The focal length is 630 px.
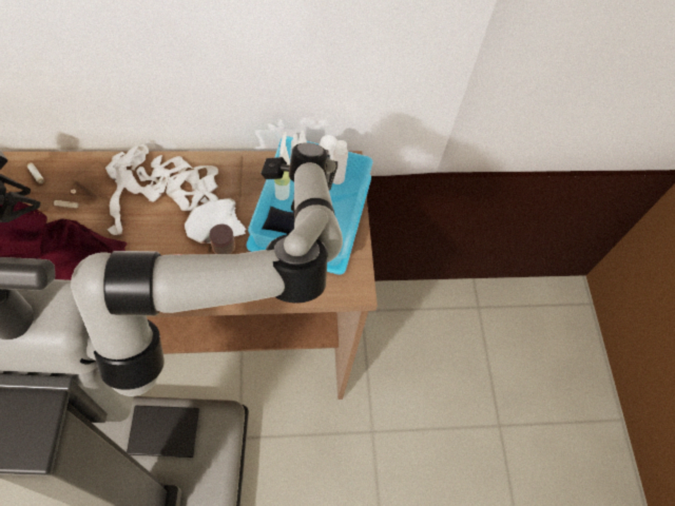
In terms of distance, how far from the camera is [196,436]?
1.945m

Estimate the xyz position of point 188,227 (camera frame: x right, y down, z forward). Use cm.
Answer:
(-35.0, -6.1, 148.8)

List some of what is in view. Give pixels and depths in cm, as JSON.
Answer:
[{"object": "tangled white elastic band", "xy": [151, 191], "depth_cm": 152.4}]

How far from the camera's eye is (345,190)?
62.41 inches

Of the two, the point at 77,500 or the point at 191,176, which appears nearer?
the point at 77,500

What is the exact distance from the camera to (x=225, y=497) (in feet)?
6.141

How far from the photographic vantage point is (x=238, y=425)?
1982mm

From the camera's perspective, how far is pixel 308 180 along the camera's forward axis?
1038 millimetres

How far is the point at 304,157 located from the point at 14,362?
551 millimetres

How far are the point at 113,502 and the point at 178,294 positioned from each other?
658 mm

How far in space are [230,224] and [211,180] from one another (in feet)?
0.426

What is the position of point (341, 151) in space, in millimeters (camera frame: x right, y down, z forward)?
(9, -237, 1476)

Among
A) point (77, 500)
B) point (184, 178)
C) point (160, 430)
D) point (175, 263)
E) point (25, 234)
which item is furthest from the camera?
point (160, 430)

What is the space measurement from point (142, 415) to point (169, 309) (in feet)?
4.084

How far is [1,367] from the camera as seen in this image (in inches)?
37.37

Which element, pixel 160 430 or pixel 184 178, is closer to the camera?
pixel 184 178

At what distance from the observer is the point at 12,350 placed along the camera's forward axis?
887 millimetres

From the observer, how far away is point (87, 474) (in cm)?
109.3
